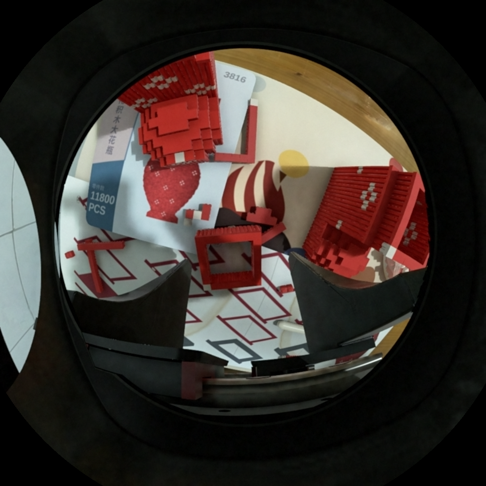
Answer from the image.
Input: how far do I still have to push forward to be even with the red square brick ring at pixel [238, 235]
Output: 1.8 cm from the fingertips.
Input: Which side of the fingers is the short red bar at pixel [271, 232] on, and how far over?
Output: 3.2 cm to the right.
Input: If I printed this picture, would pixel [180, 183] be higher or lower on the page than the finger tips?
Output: Pixel [180, 183] is higher in the picture.
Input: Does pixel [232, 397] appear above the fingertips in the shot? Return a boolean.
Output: False.
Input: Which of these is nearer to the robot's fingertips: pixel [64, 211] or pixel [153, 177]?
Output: The answer is pixel [153, 177].
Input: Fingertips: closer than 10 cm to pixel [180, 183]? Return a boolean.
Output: true
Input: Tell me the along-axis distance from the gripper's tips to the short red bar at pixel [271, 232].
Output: Still 3.1 cm.
